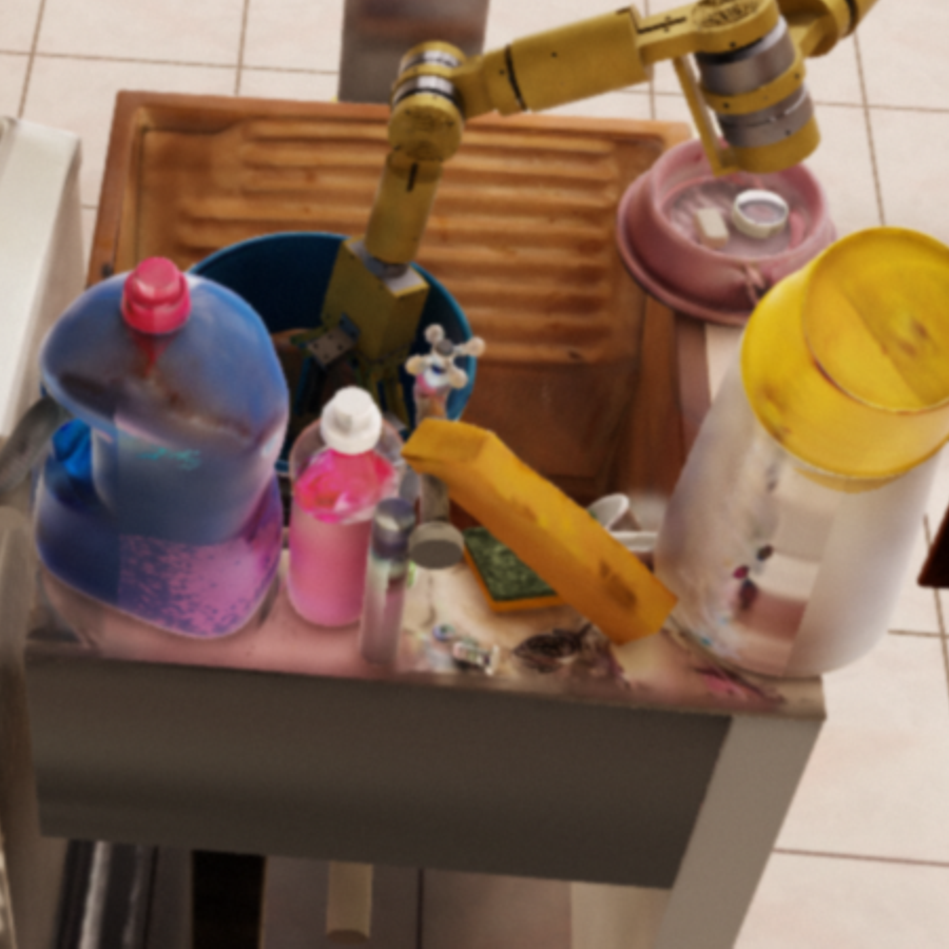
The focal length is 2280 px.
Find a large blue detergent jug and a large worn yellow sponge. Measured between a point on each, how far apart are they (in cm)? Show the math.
Large blue detergent jug: pixel (161, 469), depth: about 165.5 cm
Large worn yellow sponge: pixel (446, 454), depth: about 167.2 cm
Offset across the image: about 20.9 cm
Depth offset = 167.2 - 165.5 = 1.7 cm
Distance = sqrt(offset across the image^2 + depth offset^2) = sqrt(20.9^2 + 1.7^2) = 21.0 cm
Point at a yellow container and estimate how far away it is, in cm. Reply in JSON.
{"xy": [905, 370], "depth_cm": 153.4}
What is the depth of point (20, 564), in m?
2.140
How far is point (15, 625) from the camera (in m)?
2.150
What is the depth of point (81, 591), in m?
1.837
